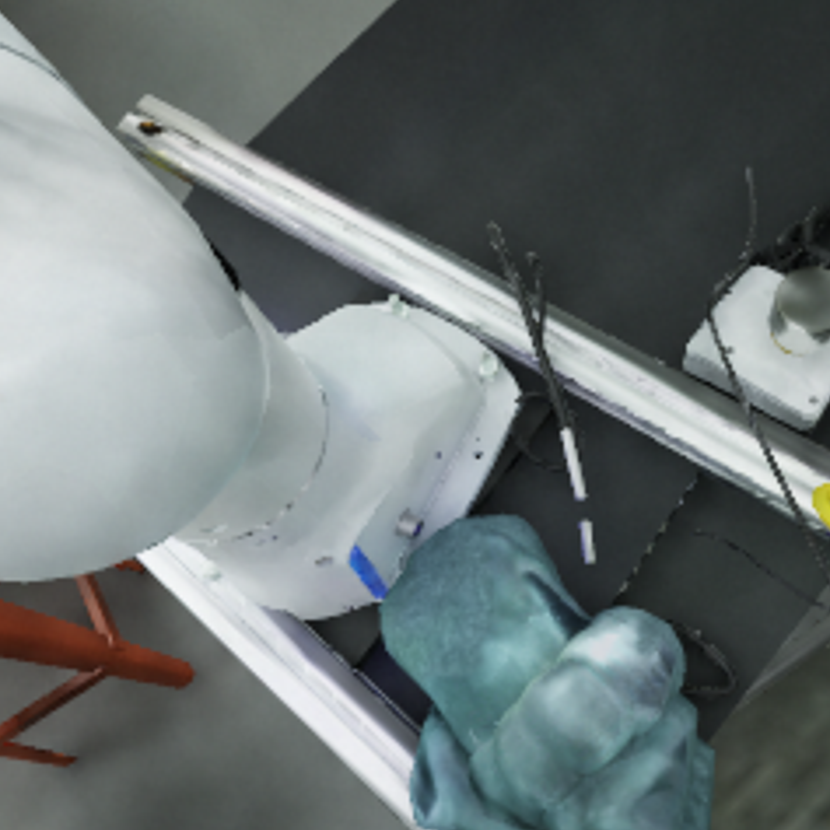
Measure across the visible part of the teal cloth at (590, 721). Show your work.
Actual span: about 14.8 cm
Edge pixels: (417, 750), (692, 705)
Span in pixels = sqrt((692 - 417)^2 + (750 - 705)^2) = 279 px
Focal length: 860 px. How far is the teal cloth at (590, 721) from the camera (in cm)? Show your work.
Distance = focal length * actual span / span in pixels = 860 * 14.8 / 279 = 45.6 cm
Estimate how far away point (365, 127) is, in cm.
70.5
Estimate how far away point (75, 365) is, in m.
0.182
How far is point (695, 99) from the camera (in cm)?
66.0
